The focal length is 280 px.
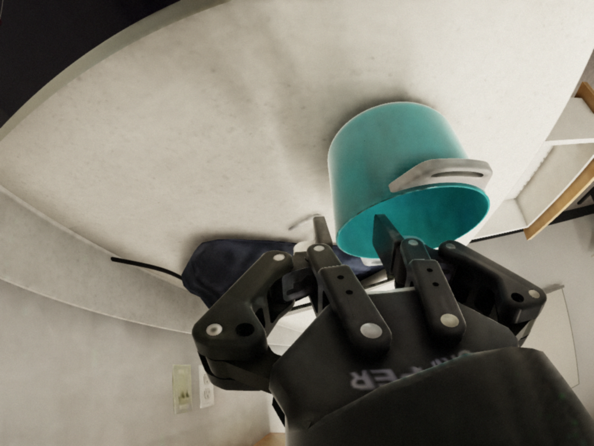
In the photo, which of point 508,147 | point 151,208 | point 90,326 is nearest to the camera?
point 508,147

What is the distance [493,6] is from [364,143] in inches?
4.99

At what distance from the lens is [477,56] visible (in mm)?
140

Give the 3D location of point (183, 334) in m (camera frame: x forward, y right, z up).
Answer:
(0.585, -0.264, -0.258)

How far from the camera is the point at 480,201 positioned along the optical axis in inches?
6.93

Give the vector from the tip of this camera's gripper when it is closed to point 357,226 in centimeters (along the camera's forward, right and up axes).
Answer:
(6.5, 1.9, 0.1)

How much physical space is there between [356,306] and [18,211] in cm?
39.5

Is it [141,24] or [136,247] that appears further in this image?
[136,247]

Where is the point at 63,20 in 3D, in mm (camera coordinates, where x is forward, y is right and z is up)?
(89, -129, 112)

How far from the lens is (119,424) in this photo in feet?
1.056

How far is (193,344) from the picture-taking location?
61.6 centimetres

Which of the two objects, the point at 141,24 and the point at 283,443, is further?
the point at 283,443

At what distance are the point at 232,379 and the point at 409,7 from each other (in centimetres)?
19.4

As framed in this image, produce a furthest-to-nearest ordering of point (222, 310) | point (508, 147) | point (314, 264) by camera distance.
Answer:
point (508, 147) > point (314, 264) > point (222, 310)

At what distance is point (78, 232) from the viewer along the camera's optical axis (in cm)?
32.1

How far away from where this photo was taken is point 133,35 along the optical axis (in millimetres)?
113

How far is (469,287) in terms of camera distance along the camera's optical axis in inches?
4.62

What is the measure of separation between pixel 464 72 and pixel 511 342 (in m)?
0.173

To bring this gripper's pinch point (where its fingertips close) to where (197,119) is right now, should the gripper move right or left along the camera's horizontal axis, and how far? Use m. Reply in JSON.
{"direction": "left", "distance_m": 0.103}

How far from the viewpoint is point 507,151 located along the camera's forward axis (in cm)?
22.9

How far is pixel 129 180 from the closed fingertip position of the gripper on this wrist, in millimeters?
208

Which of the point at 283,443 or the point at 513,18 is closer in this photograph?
the point at 513,18

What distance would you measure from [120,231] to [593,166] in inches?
33.01

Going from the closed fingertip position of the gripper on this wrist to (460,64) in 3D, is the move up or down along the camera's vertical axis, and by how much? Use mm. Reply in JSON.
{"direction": "up", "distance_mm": 111}

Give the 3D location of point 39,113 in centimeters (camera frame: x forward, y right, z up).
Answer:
(14.3, -20.0, 8.5)

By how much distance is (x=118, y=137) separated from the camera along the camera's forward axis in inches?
7.35

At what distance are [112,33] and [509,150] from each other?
1.128 feet
